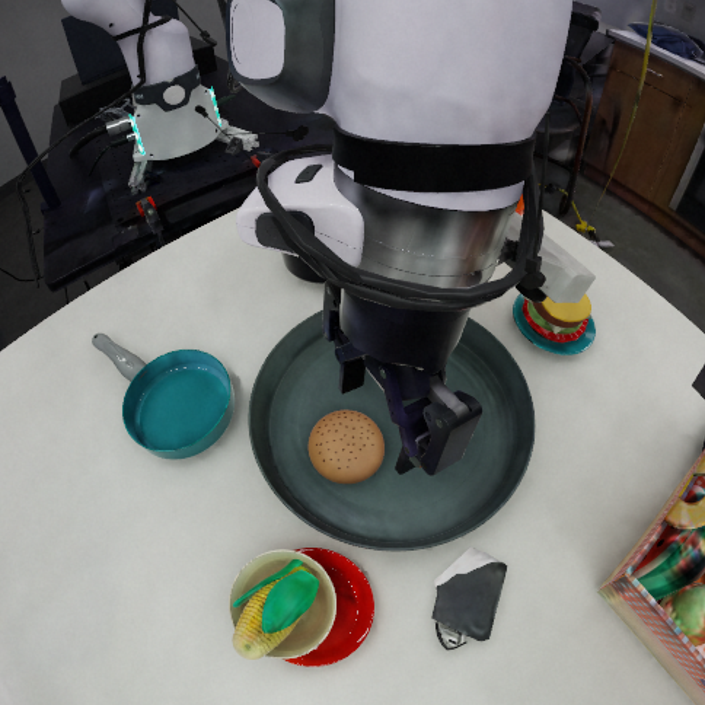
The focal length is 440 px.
nearer item, the small teal pan located at 166,410 vs pixel 294,501: pixel 294,501
pixel 525,3 distance from lens: 3.9 in
point-to-point distance the small teal pan located at 166,410–the toy burger top bun located at 345,431: 7.4 in
which nearer the toy burger top bun located at 345,431 vs pixel 245,219: pixel 245,219
lens-to-pixel 627,401 distance: 15.7 in
pixel 294,501 to pixel 525,3 straight line: 13.4 in
estimated 3D distance, pixel 536,503 to pixel 245,219: 12.7 in
pixel 663,544 vs pixel 536,503 nearer: pixel 663,544
